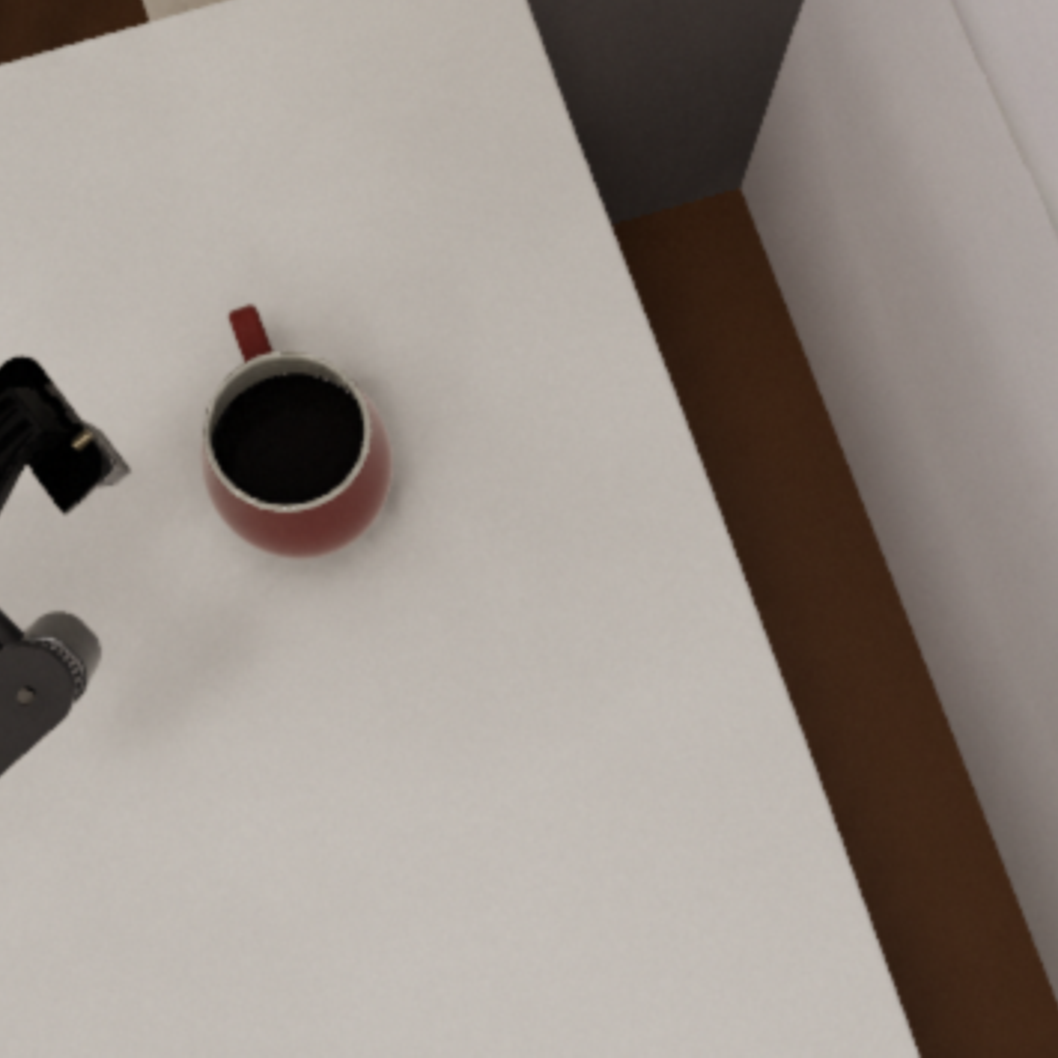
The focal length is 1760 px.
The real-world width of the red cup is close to 8.9 centimetres.
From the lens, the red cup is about 83.2 centimetres away.
